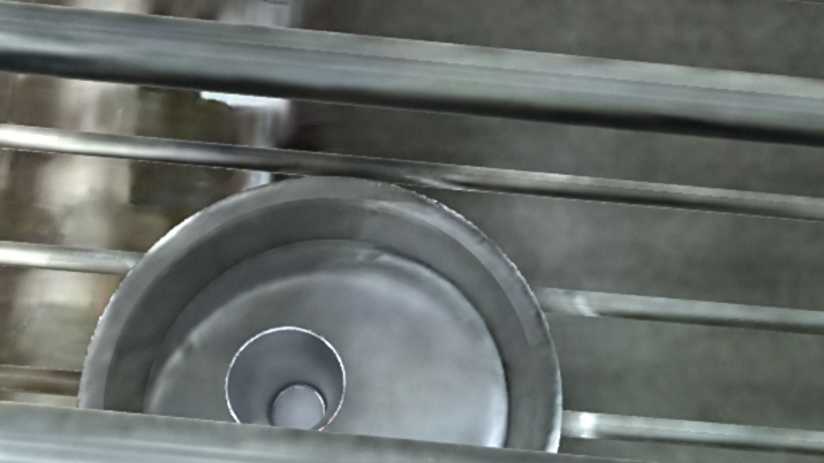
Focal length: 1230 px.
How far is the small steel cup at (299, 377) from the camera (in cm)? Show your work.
Actual size ≈ 6.4 cm
Opposite edges: (227, 371), (347, 382)
Size in the image = √((347 - 227)² + (382 - 371)²) = 121 px
Distance from the camera = focal length · actual size / size in the image = 1230 · 6.4 / 121 = 65.1 cm
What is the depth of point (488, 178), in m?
0.778
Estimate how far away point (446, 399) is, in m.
0.729
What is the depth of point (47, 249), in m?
0.744
